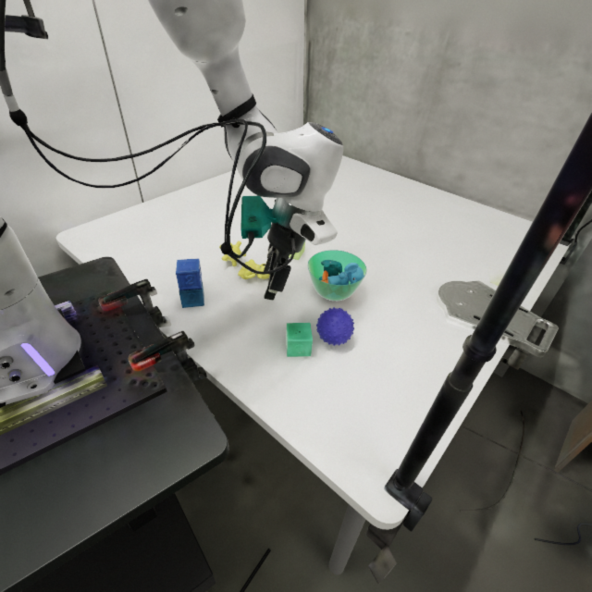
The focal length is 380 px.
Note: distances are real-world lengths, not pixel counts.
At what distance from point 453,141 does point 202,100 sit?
0.933 metres

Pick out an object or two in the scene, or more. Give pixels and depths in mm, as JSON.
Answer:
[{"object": "light blue toy", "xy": [345, 277], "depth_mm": 900}, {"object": "purple ball", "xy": [335, 322], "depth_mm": 813}, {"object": "green cube", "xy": [295, 332], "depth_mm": 818}, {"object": "blue cube", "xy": [191, 269], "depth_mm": 888}]

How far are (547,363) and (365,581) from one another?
1.210m

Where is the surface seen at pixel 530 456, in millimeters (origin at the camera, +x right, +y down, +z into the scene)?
(909, 622, 1462)

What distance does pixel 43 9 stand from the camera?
0.911 meters

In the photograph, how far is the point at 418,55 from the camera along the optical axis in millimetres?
1354

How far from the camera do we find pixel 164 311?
0.929 m

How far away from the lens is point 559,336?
5.257 feet

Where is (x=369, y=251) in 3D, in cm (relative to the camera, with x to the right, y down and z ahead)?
(22.8, -13.9, 116.8)

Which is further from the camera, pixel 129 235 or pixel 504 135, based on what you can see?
pixel 504 135

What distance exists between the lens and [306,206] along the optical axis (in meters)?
0.673

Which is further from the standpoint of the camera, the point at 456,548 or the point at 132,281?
the point at 456,548

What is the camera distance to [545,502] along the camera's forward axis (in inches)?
52.52

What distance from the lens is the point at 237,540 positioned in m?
1.207

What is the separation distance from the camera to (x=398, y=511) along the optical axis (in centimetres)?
60.3

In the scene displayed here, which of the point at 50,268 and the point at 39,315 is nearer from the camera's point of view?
the point at 39,315

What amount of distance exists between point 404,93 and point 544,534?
1635 mm

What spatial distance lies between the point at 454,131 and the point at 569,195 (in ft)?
4.241
